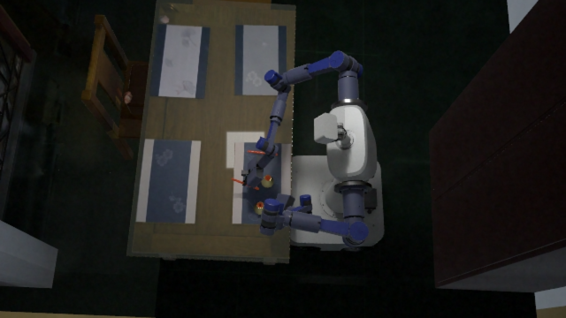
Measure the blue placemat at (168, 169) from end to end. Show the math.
Real size ≈ 45.2 cm
Endpoints: (165, 222), (171, 139)
Apparent size = √((171 - 165)² + (222 - 139)²) = 83 px
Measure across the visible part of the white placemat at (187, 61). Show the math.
Real size ≈ 30.8 cm
Endpoints: (153, 59), (207, 63)
Apparent size = √((207 - 153)² + (63 - 59)²) = 54 px
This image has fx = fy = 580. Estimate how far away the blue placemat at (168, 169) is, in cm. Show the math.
Distance = focal length · real size / apparent size = 580 · 45.2 / 83 = 315.9 cm
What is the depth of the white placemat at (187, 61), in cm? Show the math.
Distance = focal length · real size / apparent size = 580 · 30.8 / 54 = 330.8 cm
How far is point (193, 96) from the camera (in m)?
3.202
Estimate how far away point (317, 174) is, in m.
3.550
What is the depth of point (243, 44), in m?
3.318
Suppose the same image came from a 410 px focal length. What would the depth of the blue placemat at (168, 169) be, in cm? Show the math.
Distance = focal length · real size / apparent size = 410 · 45.2 / 83 = 223.3 cm
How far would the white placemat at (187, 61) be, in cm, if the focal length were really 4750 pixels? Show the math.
Distance = focal length · real size / apparent size = 4750 · 30.8 / 54 = 2709.3 cm
